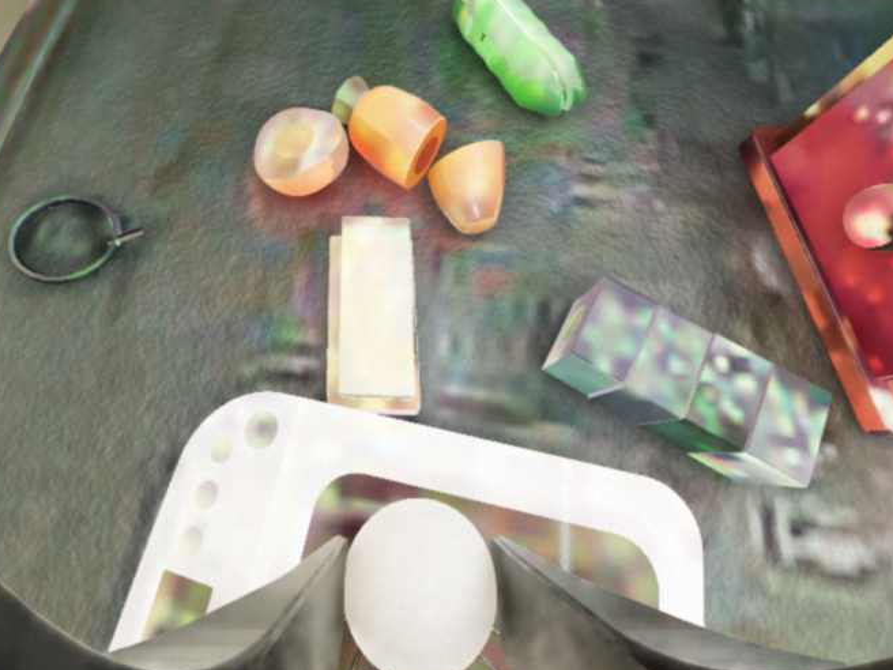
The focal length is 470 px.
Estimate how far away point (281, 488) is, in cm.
16.0
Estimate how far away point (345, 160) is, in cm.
22.2
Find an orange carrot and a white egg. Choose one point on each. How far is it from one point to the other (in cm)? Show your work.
Orange carrot: pixel (403, 154), depth ≈ 21.2 cm
White egg: pixel (414, 580), depth ≈ 9.2 cm
Difference in the image plane ≈ 11.3 cm
Depth difference = 21.2 - 9.2 = 12.0 cm
Distance = sqrt(difference in the image plane^2 + depth difference^2) = sqrt(11.3^2 + 12.0^2) = 16.5 cm
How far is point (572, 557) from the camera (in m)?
0.154
